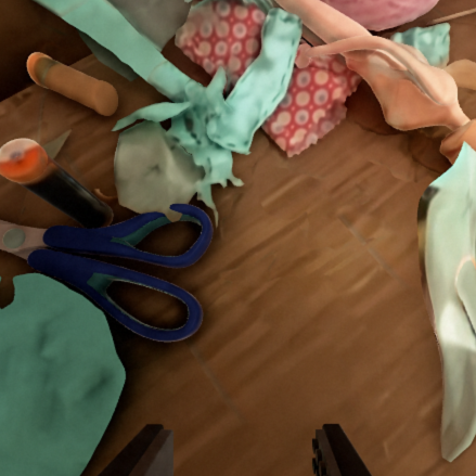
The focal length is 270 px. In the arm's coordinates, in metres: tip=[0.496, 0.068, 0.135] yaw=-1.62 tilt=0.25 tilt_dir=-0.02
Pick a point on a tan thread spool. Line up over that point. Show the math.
Tan thread spool: at (73, 82)
Where the gripper would land: (256, 401)
Gap right in the image ≈ -0.125 m
Gap up in the image ≈ 0.201 m
Image right, in the arm's axes = (cos(yaw), sin(yaw)) = (cos(-1.62), sin(-1.62)) = (-0.049, -0.999)
Image up, in the arm's axes = (-sin(yaw), cos(yaw)) = (0.999, -0.049)
Move = gap right × image right + gap up × image up = -0.125 × (-0.049, -0.999) + 0.201 × (0.999, -0.049) = (0.207, 0.115) m
Goal = tip + move = (0.496, 0.068) + (0.207, 0.115) = (0.703, 0.183) m
Length of the move = √(0.207² + 0.115²) = 0.237 m
Already lined up (within 0.02 m)? 0.237 ≥ 0.02, so no
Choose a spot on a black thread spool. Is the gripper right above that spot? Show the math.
Black thread spool: at (77, 198)
Where the gripper would land: (256, 401)
Gap right in the image ≈ -0.097 m
Gap up in the image ≈ 0.107 m
Image right, in the arm's axes = (cos(yaw), sin(yaw)) = (cos(-1.62), sin(-1.62)) = (-0.049, -0.999)
Image up, in the arm's axes = (-sin(yaw), cos(yaw)) = (0.999, -0.049)
Move = gap right × image right + gap up × image up = -0.097 × (-0.049, -0.999) + 0.107 × (0.999, -0.049) = (0.112, 0.092) m
Goal = tip + move = (0.496, 0.068) + (0.112, 0.092) = (0.608, 0.160) m
Length of the move = √(0.112² + 0.092²) = 0.145 m
Lined up (within 0.02 m)? 0.145 ≥ 0.02, so no
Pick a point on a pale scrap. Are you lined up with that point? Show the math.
Pale scrap: at (152, 166)
Where the gripper would land: (256, 401)
Gap right in the image ≈ -0.065 m
Gap up in the image ≈ 0.136 m
Image right, in the arm's axes = (cos(yaw), sin(yaw)) = (cos(-1.62), sin(-1.62)) = (-0.049, -0.999)
Image up, in the arm's axes = (-sin(yaw), cos(yaw)) = (0.999, -0.049)
Move = gap right × image right + gap up × image up = -0.065 × (-0.049, -0.999) + 0.136 × (0.999, -0.049) = (0.139, 0.058) m
Goal = tip + move = (0.496, 0.068) + (0.139, 0.058) = (0.635, 0.126) m
Length of the move = √(0.139² + 0.058²) = 0.151 m
Lined up (within 0.02 m)? 0.151 ≥ 0.02, so no
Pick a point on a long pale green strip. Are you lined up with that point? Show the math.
Long pale green strip: at (468, 192)
Where the gripper would land: (256, 401)
Gap right in the image ≈ 0.106 m
Gap up in the image ≈ 0.103 m
Image right, in the arm's axes = (cos(yaw), sin(yaw)) = (cos(-1.62), sin(-1.62)) = (-0.049, -0.999)
Image up, in the arm's axes = (-sin(yaw), cos(yaw)) = (0.999, -0.049)
Move = gap right × image right + gap up × image up = 0.106 × (-0.049, -0.999) + 0.103 × (0.999, -0.049) = (0.098, -0.111) m
Goal = tip + move = (0.496, 0.068) + (0.098, -0.111) = (0.594, -0.043) m
Length of the move = √(0.098² + (-0.111)²) = 0.148 m
Lined up (within 0.02 m)? 0.148 ≥ 0.02, so no
